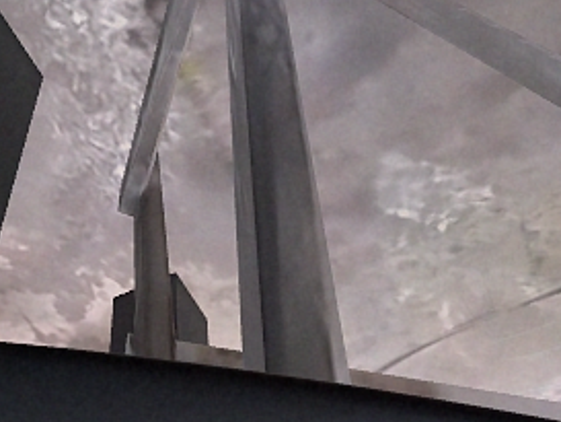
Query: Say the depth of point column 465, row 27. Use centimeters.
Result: 57.4 centimeters
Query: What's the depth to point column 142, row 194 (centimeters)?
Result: 90.3 centimeters
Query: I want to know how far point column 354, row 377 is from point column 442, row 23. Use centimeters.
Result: 36.9 centimeters
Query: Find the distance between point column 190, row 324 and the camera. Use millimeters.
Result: 1269 millimeters
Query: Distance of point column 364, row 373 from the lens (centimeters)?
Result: 78.2 centimeters
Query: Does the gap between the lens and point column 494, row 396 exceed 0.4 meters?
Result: yes
